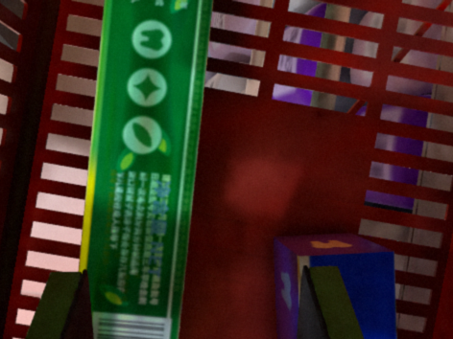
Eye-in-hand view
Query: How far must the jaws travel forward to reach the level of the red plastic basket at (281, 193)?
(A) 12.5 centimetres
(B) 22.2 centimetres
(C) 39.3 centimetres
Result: A
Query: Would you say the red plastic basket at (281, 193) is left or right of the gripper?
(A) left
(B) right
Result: B
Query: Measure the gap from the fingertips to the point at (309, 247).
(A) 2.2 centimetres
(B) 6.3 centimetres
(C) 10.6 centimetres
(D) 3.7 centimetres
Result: C
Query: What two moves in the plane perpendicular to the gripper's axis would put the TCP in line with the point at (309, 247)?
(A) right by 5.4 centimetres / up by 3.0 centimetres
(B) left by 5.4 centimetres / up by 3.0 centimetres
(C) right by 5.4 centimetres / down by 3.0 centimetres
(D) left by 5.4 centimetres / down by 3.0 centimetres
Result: C
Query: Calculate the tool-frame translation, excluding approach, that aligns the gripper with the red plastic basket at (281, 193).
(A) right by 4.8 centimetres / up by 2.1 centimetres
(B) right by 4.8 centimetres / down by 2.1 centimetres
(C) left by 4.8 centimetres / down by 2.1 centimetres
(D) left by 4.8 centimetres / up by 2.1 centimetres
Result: B
